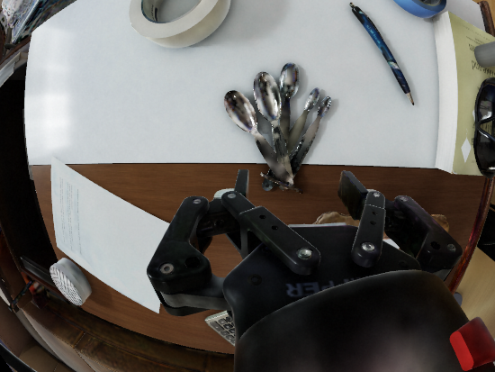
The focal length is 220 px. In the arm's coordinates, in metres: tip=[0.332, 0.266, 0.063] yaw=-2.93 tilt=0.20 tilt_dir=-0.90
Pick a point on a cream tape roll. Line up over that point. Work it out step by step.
Cream tape roll: at (143, 7)
Going straight down, the gripper lands at: (289, 162)
Gap right in the picture ≈ -0.165 m
Gap up in the picture ≈ 0.181 m
Picture right, in the arm's axes = (cos(yaw), sin(yaw)) = (cos(-2.93), sin(-2.93)) = (-0.978, -0.210)
Picture up, in the arm's axes = (-sin(yaw), cos(yaw)) = (0.210, -0.978)
Move = gap right * picture right + gap up * picture up = -0.165 * (-0.978, -0.210) + 0.181 * (0.210, -0.978) = (0.199, -0.142) m
Target = tip + move = (0.332, 0.266) + (0.199, -0.142) = (0.531, 0.124) m
Length of the move = sqrt(0.199^2 + (-0.142)^2) = 0.244 m
Lined up before moving (within 0.02 m)? 0.244 >= 0.02, so no
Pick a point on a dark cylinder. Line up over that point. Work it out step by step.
Dark cylinder: at (478, 54)
Going straight down, the gripper lands at: (289, 162)
Gap right in the picture ≈ 0.243 m
Gap up in the picture ≈ 0.161 m
Picture right, in the arm's axes = (cos(yaw), sin(yaw)) = (cos(-2.93), sin(-2.93)) = (-0.978, -0.210)
Picture up, in the arm's axes = (-sin(yaw), cos(yaw)) = (0.210, -0.978)
Move = gap right * picture right + gap up * picture up = 0.243 * (-0.978, -0.210) + 0.161 * (0.210, -0.978) = (-0.204, -0.208) m
Target = tip + move = (0.332, 0.266) + (-0.204, -0.208) = (0.128, 0.058) m
Length of the move = sqrt((-0.204)^2 + (-0.208)^2) = 0.291 m
Lined up before moving (within 0.02 m)? 0.291 >= 0.02, so no
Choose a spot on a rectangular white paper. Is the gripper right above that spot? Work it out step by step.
Rectangular white paper: at (83, 204)
Going straight down, the gripper lands at: (289, 162)
Gap right in the picture ≈ -0.326 m
Gap up in the picture ≈ -0.079 m
Picture right, in the arm's axes = (cos(yaw), sin(yaw)) = (cos(-2.93), sin(-2.93)) = (-0.978, -0.210)
Picture up, in the arm's axes = (-sin(yaw), cos(yaw)) = (0.210, -0.978)
Move = gap right * picture right + gap up * picture up = -0.326 * (-0.978, -0.210) + (-0.079) * (0.210, -0.978) = (0.302, 0.146) m
Target = tip + move = (0.332, 0.266) + (0.302, 0.146) = (0.634, 0.412) m
Length of the move = sqrt(0.302^2 + 0.146^2) = 0.335 m
Lined up (within 0.02 m)? 0.335 >= 0.02, so no
